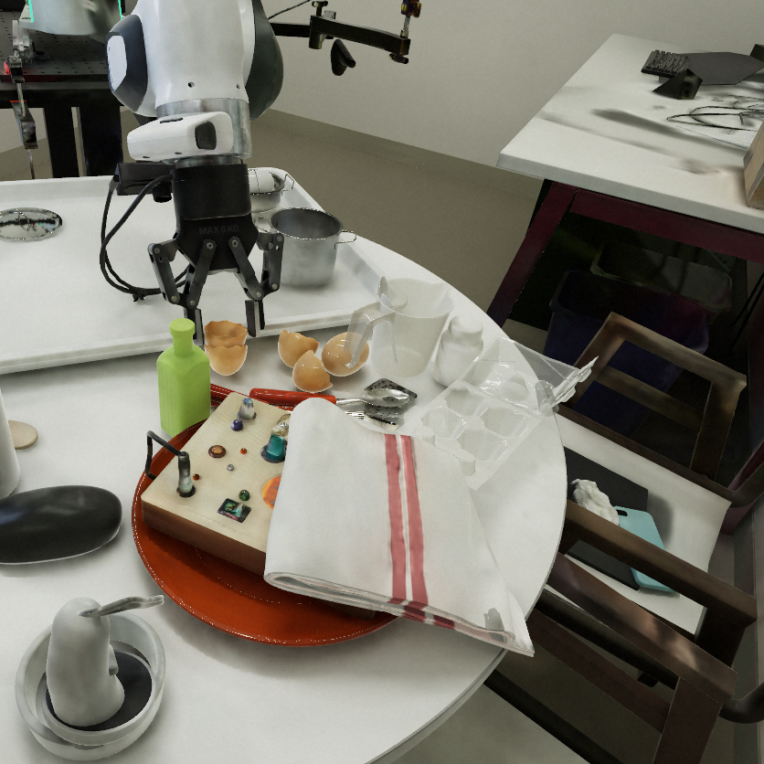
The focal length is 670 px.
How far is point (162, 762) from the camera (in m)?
0.412
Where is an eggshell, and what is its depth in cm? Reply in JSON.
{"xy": [235, 334], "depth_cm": 72.2}
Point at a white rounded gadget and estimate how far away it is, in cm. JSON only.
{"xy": [89, 714], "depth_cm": 37.4}
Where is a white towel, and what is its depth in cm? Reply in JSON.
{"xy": [403, 528], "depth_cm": 48.6}
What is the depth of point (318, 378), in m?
0.680
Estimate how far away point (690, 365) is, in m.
1.110
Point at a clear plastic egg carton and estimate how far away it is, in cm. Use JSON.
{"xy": [475, 407], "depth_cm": 67.5}
